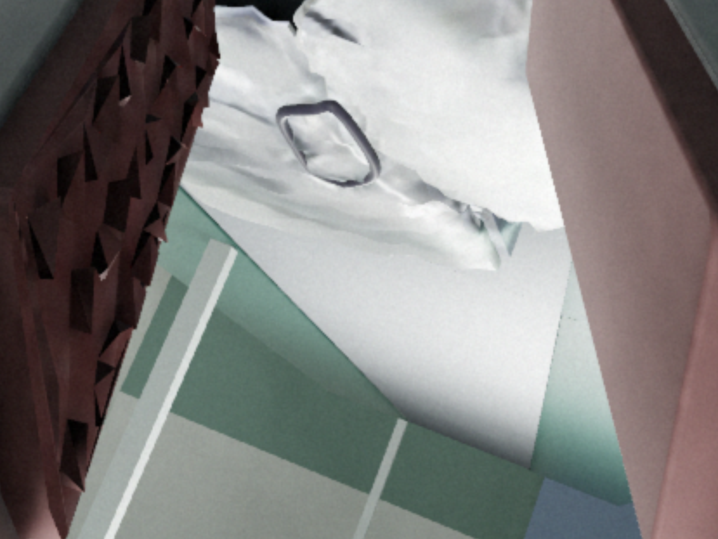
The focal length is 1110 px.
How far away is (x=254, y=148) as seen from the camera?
0.744 metres

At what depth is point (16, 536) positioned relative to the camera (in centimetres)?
5.4

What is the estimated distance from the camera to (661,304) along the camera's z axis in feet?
0.168

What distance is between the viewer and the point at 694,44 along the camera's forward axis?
5.6cm

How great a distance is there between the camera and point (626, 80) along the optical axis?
0.058 meters

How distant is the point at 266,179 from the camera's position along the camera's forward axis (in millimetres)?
845

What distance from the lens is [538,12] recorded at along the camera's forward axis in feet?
0.294

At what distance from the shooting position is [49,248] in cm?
4.7

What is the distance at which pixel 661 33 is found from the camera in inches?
2.27
